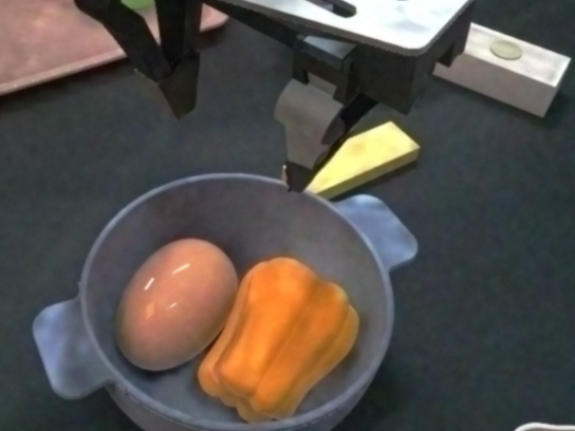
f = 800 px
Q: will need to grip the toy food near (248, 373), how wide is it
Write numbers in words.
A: Forty-three millimetres.
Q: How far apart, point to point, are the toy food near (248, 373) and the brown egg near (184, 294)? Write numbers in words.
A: Thirty-nine millimetres.
